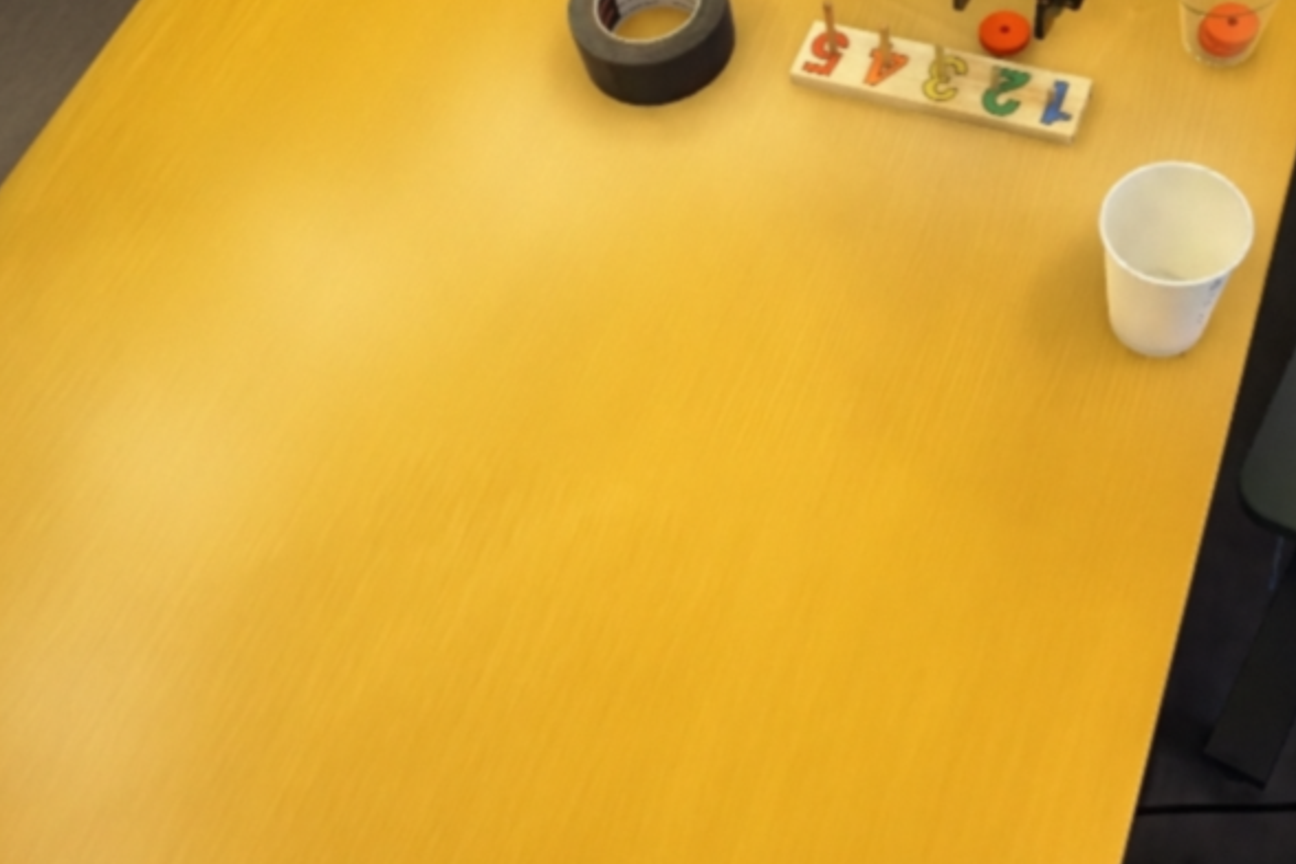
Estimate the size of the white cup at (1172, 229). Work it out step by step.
True size ~ 12.0 cm
Endpoints: (1115, 331), (1207, 168)
Size in the image = sqrt((1207 - 1115)**2 + (331 - 168)**2) = 187 px
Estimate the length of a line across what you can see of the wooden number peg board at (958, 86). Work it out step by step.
True size ~ 21.4 cm
Endpoints: (805, 39), (1080, 124)
Size in the image = sqrt((1080 - 805)**2 + (124 - 39)**2) = 288 px
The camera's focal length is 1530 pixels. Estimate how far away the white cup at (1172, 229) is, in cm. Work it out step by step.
Distance = focal length * true size / size in the image = 1530 * 12.0 / 187 = 98.2 cm
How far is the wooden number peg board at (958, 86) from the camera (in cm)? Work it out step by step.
Distance = focal length * true size / size in the image = 1530 * 21.4 / 288 = 113.7 cm
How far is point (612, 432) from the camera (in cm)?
98.9
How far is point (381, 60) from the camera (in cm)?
118.4
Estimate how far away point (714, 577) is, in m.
0.93
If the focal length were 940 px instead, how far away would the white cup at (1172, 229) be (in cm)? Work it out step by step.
Distance = focal length * true size / size in the image = 940 * 12.0 / 187 = 60.3 cm
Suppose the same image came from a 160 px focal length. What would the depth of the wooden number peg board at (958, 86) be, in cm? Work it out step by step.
Distance = focal length * true size / size in the image = 160 * 21.4 / 288 = 11.9 cm
